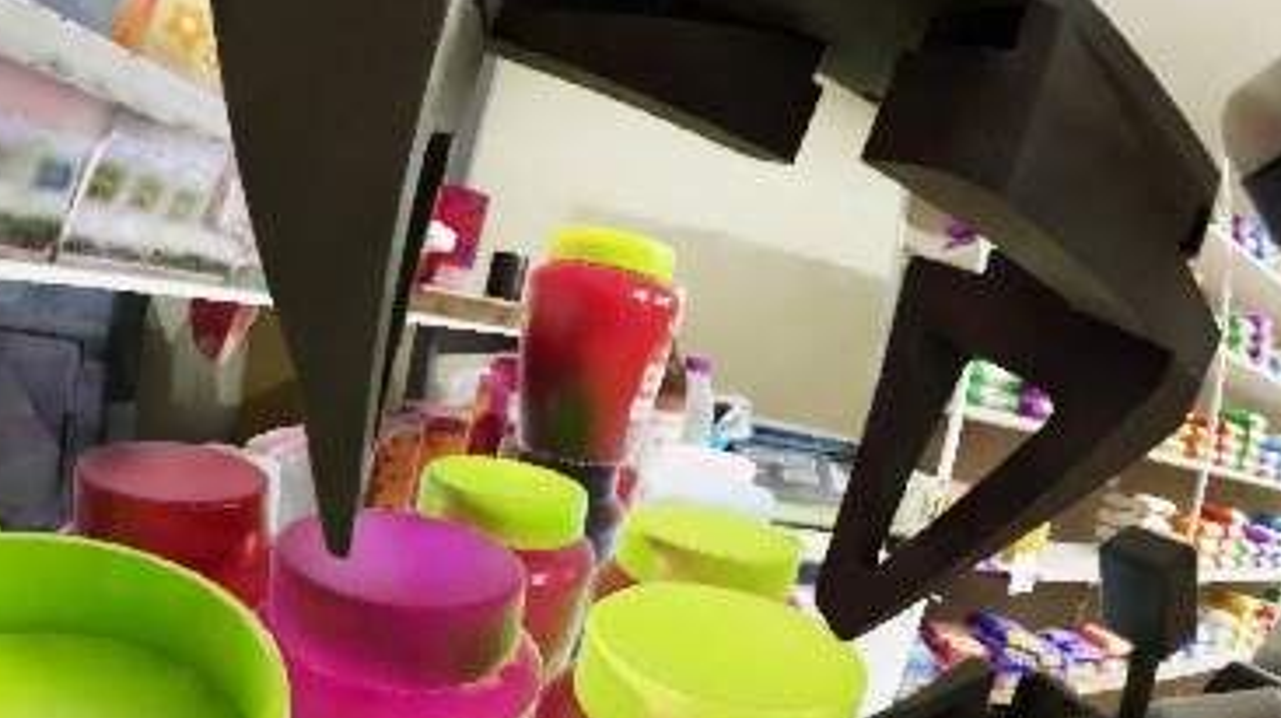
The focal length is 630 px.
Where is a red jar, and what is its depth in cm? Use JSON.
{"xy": [579, 376], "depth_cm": 37.8}
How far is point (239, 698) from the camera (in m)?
0.090
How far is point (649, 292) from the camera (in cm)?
38.4
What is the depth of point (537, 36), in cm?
7.9
